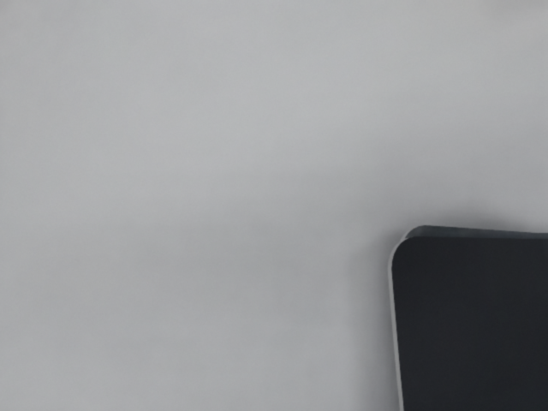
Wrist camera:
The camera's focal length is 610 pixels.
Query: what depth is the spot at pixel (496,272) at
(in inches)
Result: 7.9 in
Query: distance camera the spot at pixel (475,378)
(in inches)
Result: 7.4 in
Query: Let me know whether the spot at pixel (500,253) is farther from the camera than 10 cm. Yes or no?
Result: Yes
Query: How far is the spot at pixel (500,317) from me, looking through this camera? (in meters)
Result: 0.198 m
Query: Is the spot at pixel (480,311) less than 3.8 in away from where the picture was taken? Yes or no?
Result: No
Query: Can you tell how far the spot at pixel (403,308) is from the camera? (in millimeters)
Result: 181 mm
